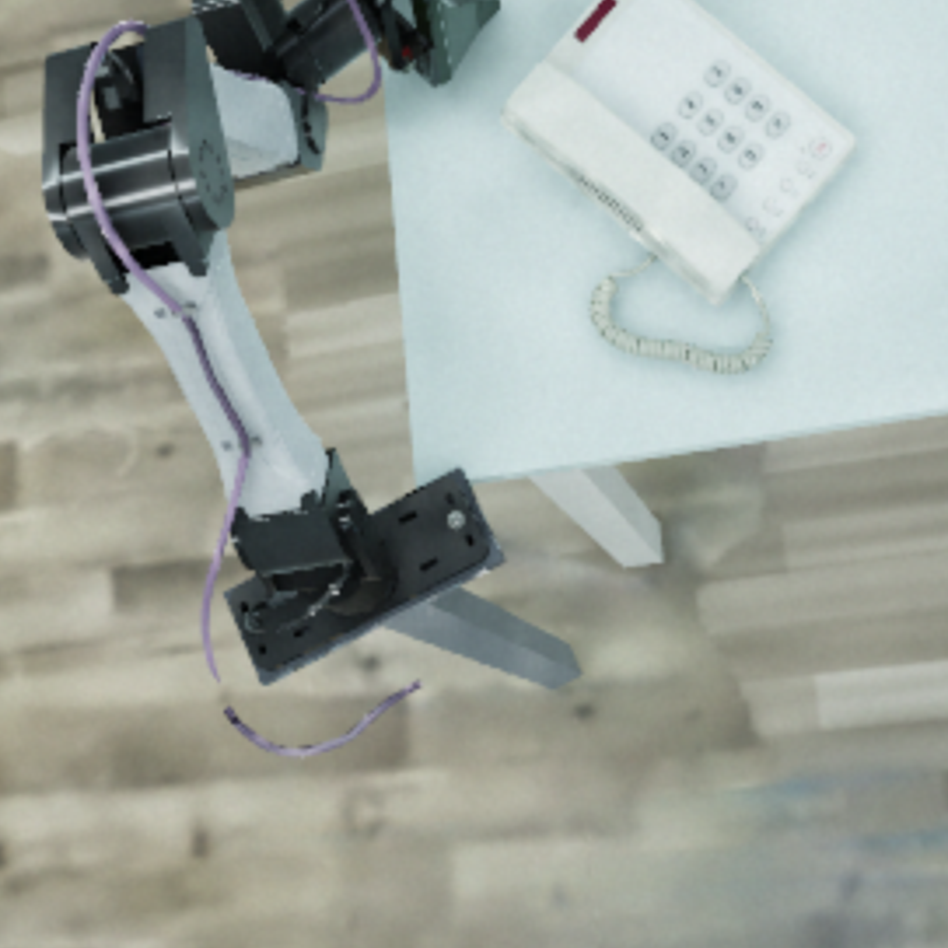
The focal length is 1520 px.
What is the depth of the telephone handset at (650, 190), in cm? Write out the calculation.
Physical size: about 21.2 cm
Edge pixels: (521, 81), (748, 273)
Size in the image = sqrt((748 - 521)^2 + (273 - 81)^2) = 297 px
Distance from the camera = focal length * physical size / size in the image = 1520 * 21.2 / 297 = 108.5 cm
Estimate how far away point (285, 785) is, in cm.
195.5
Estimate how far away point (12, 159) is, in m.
2.197
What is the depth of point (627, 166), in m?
1.067
